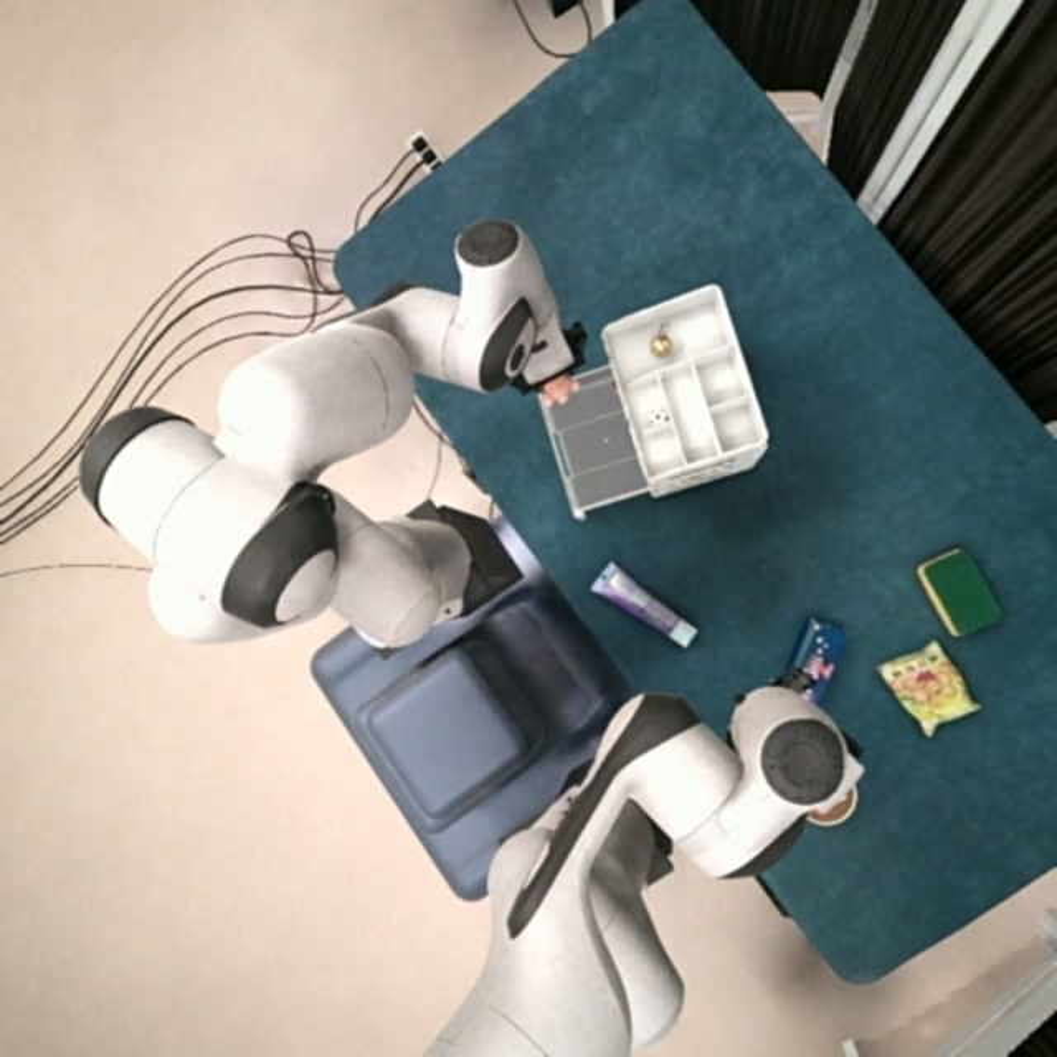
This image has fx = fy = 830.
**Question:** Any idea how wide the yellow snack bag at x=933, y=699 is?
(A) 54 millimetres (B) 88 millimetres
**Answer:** B

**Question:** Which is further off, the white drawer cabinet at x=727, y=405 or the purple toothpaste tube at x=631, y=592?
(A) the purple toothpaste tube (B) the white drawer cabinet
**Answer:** A

